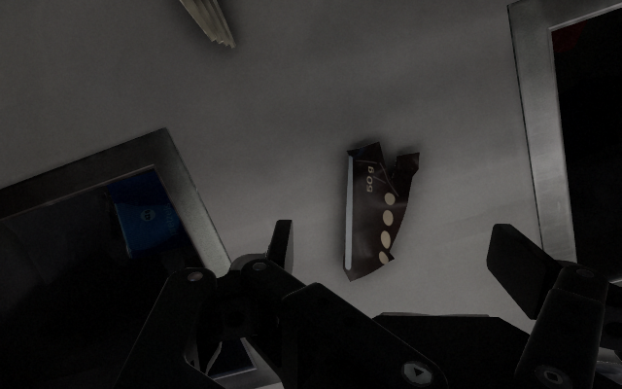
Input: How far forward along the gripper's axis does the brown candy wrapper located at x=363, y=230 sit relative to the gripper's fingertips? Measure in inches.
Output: 1.0in.
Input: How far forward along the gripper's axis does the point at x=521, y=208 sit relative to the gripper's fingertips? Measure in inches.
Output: 1.5in.
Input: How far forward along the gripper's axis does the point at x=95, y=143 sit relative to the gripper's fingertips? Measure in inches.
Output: 1.6in.
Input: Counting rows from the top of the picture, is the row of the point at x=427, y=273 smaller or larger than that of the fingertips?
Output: Larger.
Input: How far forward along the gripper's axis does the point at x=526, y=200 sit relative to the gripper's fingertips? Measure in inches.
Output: 1.5in.
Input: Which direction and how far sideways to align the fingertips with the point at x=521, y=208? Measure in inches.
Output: 3.3in to the right.
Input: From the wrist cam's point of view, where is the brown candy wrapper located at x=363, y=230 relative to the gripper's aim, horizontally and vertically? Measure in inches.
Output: 0.3in to the left; 0.5in down.
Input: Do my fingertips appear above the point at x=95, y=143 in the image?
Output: No.
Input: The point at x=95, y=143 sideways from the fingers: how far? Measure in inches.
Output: 6.2in to the left.
